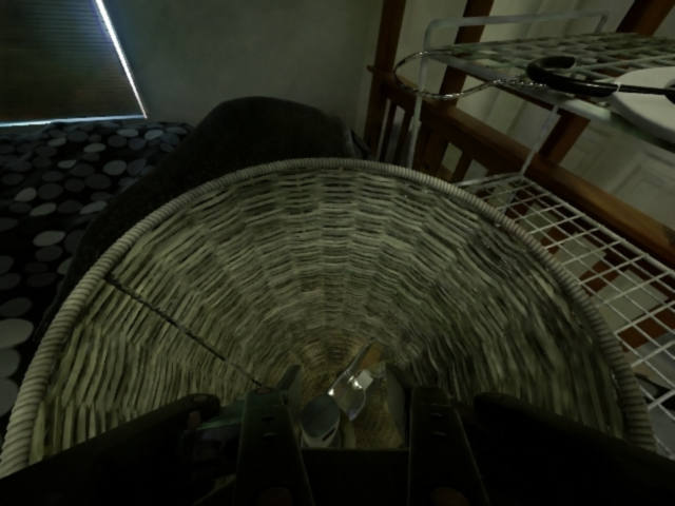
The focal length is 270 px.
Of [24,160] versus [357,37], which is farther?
[357,37]

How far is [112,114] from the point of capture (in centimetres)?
84.5

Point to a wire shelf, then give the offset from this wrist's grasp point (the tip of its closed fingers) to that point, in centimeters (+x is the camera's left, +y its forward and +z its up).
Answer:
(470, 67), offset (-9.5, 6.4, 20.4)

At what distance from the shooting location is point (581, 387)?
0.139 meters

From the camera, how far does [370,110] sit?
1.090m

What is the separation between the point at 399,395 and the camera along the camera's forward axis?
0.107 m

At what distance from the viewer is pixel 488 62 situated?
1.242 meters

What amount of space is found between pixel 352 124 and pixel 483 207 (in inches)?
45.35

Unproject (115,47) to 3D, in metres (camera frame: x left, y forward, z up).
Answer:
(0.612, 0.747, 0.566)

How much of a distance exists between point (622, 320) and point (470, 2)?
1.342m

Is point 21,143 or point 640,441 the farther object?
point 21,143

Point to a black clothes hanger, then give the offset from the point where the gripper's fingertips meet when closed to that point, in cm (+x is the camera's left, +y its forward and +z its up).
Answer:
(552, 79), offset (-11.4, 1.2, 16.2)

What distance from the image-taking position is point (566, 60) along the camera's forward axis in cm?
17.1

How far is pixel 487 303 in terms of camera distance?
0.213 m

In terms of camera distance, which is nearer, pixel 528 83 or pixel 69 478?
pixel 69 478

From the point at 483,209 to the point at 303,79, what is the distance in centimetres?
104.5

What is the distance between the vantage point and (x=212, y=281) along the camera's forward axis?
23.0cm

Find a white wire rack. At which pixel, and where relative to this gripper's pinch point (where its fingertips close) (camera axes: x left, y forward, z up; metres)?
(544,192), offset (-0.314, 0.279, 0.160)

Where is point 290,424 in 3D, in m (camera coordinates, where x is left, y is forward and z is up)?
(0.011, 0.062, -0.039)

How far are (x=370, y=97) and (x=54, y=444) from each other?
1209 millimetres
